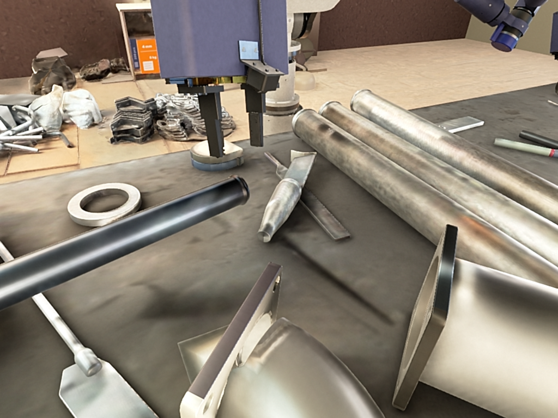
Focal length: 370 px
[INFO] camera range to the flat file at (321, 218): 47 cm
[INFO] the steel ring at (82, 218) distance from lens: 45 cm
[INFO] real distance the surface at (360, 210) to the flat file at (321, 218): 6 cm
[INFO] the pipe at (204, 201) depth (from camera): 35 cm
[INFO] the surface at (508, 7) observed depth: 107 cm
